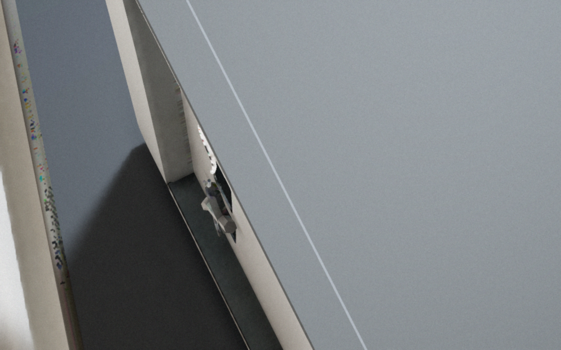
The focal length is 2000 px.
Measured from the camera, the point at (529,329) is 605 millimetres away.
As for the point at (3,235) and the point at (551,326), the farther away is the point at (3,235).
The z-distance from the camera to the point at (550,248) is 611 millimetres.
The direct distance between the point at (447,97) and the point at (3,235) works out to 420 millimetres.
